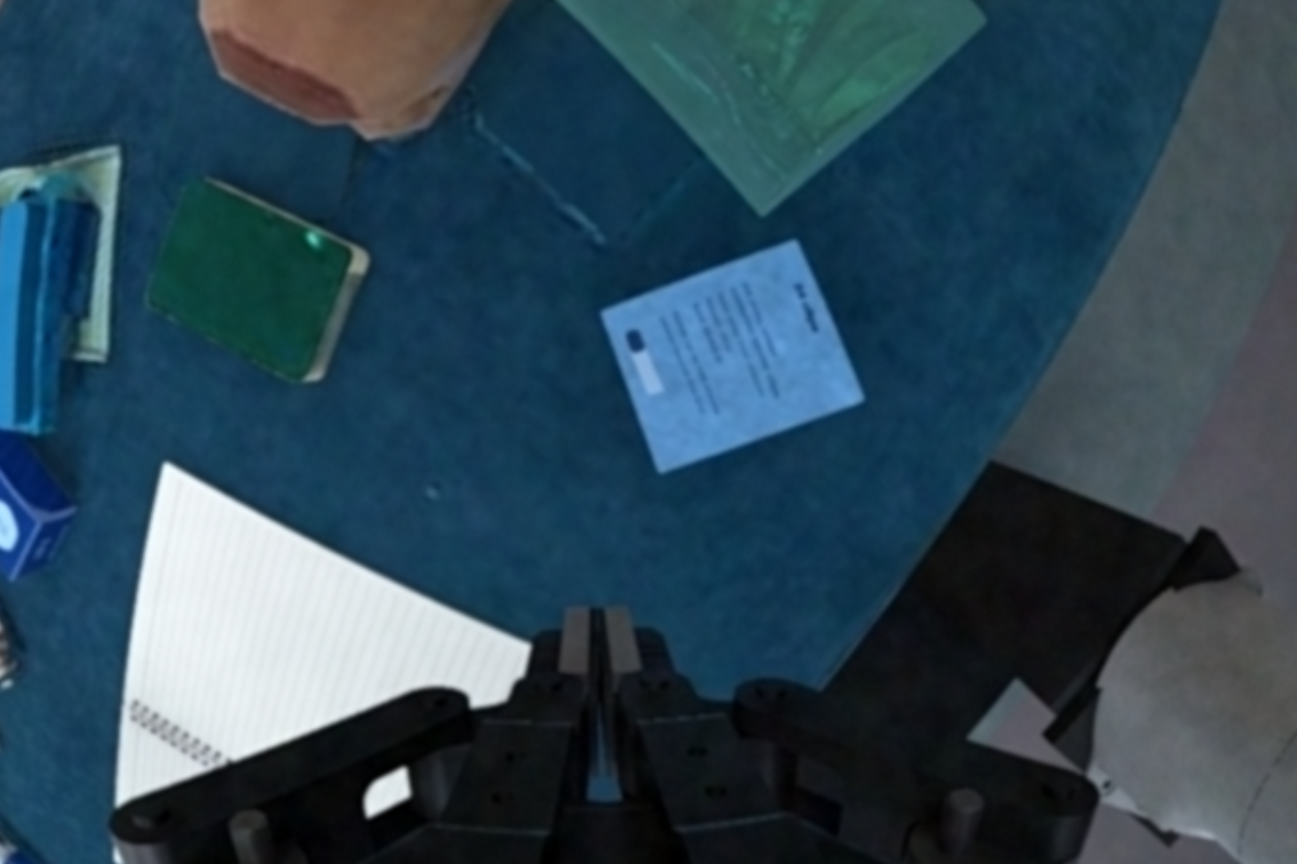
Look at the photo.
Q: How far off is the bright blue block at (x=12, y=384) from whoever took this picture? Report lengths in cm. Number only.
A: 29.6
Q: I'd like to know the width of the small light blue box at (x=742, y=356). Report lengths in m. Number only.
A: 0.089
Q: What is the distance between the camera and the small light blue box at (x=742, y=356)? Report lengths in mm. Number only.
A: 283
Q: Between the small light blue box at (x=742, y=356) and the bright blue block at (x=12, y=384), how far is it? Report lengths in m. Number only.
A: 0.386
